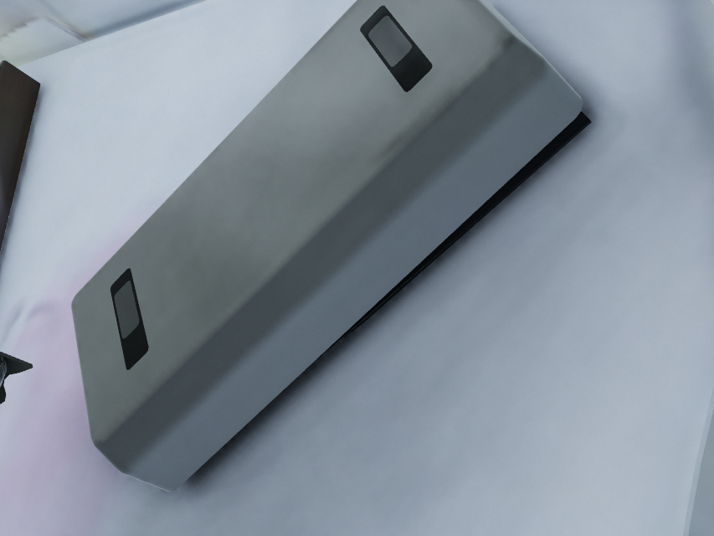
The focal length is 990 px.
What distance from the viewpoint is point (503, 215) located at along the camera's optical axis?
0.178m

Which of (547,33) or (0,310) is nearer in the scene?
(547,33)

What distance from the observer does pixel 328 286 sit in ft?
0.579

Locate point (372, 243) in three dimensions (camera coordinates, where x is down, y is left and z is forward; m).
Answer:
(-0.004, -0.003, 0.174)

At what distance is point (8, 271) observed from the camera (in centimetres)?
30.8

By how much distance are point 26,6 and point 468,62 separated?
0.810ft

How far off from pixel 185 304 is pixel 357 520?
0.172 feet

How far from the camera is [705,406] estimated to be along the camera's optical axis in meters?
0.136

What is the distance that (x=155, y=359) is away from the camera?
0.612ft

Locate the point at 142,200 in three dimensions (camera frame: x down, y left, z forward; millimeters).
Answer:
(-18, 58, 270)

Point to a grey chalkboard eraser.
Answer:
[281, 208]

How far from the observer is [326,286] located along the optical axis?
0.578ft

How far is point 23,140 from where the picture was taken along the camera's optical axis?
0.344m

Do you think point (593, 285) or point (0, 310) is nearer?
point (593, 285)

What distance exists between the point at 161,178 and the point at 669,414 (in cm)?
16.8

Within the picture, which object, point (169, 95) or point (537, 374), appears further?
point (169, 95)

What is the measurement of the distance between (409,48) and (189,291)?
61 mm

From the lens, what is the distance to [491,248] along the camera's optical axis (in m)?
0.176
